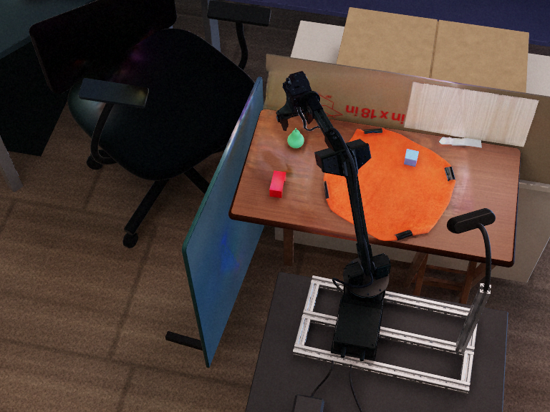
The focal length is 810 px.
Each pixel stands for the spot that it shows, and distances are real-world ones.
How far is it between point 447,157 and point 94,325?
4.006ft

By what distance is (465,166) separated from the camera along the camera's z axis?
1.985 m

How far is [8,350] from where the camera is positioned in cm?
248.2

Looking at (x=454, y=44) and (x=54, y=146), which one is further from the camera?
(x=54, y=146)

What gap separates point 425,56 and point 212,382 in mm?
1126

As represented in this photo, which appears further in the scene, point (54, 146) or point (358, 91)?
point (54, 146)

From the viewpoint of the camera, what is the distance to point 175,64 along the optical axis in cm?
253.5

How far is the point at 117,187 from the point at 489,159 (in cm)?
135.4

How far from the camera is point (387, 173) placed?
197.3cm

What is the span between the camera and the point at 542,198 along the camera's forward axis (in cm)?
216.4

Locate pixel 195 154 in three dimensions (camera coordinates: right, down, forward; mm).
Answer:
(-230, -150, 2346)

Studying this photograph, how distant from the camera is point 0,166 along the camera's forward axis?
2.695m

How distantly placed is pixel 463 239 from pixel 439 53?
574 millimetres

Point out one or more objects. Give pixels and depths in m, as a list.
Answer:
- red arch block (274, 189): 1.918 m

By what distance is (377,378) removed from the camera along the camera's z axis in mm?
1733

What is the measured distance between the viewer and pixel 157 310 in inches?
100.46

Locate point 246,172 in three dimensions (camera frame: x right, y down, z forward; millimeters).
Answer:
(-69, -83, 1983)
